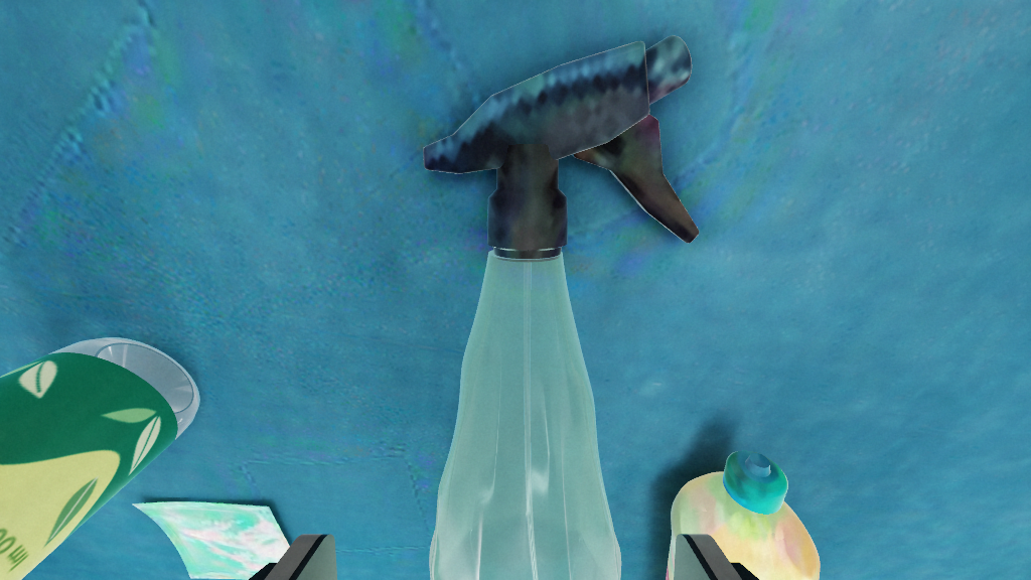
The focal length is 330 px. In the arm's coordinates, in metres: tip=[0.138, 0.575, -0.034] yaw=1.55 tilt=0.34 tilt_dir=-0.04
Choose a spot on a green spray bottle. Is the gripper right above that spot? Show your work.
Green spray bottle: at (553, 494)
Where the gripper would land: (509, 428)
Offset right in the image ≈ 0.017 m
Offset up in the image ≈ -0.026 m
Image right, in the arm's axes = (cos(yaw), sin(yaw)) = (cos(1.55), sin(1.55)) = (0.021, 1.000)
Image up, in the arm's axes = (-sin(yaw), cos(yaw)) = (-1.000, 0.021)
Move = offset right * image right + offset up * image up = 0.017 * (0.021, 1.000) + (-0.026) * (-1.000, 0.021) = (0.026, 0.016) m
Target = tip + move = (0.138, 0.575) + (0.026, 0.016) = (0.164, 0.591) m
Length of the move = sqrt(0.026^2 + 0.016^2) = 0.031 m
Lined up (within 0.02 m)? 0.031 >= 0.02, so no
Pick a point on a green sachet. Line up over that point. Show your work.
Green sachet: at (221, 554)
Where the gripper would land: (509, 428)
Offset right in the image ≈ -0.217 m
Offset up in the image ≈ -0.186 m
Image right, in the arm's axes = (cos(yaw), sin(yaw)) = (cos(1.55), sin(1.55)) = (0.021, 1.000)
Image up, in the arm's axes = (-sin(yaw), cos(yaw)) = (-1.000, 0.021)
Move = offset right * image right + offset up * image up = -0.217 * (0.021, 1.000) + (-0.186) * (-1.000, 0.021) = (0.181, -0.221) m
Target = tip + move = (0.138, 0.575) + (0.181, -0.221) = (0.319, 0.354) m
Length of the move = sqrt(0.181^2 + (-0.221)^2) = 0.286 m
Lined up before moving (within 0.02 m)? 0.286 >= 0.02, so no
